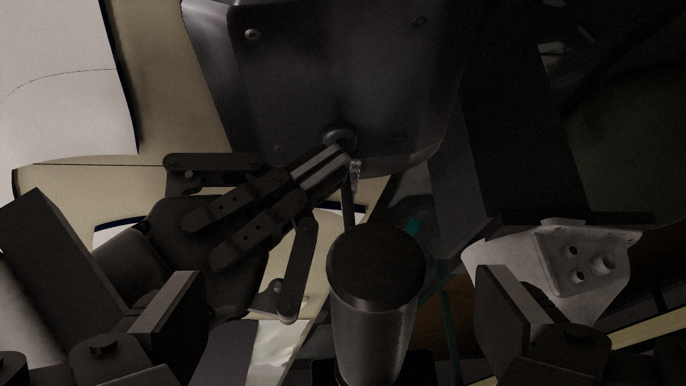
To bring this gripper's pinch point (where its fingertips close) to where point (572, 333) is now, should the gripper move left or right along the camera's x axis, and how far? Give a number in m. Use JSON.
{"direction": "right", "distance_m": 0.044}

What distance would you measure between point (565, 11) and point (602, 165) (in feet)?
1.43

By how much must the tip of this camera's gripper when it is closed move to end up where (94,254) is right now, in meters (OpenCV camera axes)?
(-0.129, 0.003, 0.130)

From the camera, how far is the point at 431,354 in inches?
11.40

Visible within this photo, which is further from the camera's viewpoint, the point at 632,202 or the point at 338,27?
the point at 632,202

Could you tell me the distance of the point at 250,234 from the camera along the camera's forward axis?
0.987ft

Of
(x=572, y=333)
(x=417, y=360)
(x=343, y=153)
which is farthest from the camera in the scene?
(x=343, y=153)

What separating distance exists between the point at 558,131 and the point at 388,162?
0.35m

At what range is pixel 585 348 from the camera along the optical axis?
9.8 cm

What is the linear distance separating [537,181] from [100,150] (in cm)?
49.5

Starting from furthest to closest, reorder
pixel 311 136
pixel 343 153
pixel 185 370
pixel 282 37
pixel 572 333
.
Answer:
pixel 311 136 > pixel 343 153 > pixel 282 37 > pixel 185 370 > pixel 572 333

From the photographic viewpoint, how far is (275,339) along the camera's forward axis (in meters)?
1.10

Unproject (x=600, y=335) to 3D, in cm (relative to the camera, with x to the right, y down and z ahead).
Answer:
(4.9, 2.7, 10.2)

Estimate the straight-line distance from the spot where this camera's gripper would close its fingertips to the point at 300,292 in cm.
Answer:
14.9

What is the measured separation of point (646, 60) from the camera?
1.74 m

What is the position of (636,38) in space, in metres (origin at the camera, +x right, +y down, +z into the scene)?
(0.874, -0.459, 1.593)

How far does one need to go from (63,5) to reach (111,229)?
12.05 inches

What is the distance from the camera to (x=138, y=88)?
36.1cm

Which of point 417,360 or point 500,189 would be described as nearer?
point 417,360

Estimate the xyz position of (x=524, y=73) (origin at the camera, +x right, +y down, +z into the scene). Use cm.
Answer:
(25.1, -16.6, 74.2)

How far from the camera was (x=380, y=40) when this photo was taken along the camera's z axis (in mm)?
319

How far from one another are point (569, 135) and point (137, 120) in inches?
53.28

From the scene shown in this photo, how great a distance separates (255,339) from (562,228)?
0.68 m

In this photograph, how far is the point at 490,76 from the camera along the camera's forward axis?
28.64 inches

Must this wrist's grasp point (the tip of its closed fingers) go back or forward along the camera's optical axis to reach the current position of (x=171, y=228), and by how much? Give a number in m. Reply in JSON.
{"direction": "forward", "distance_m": 0.155}

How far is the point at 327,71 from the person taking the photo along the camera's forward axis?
1.115 feet
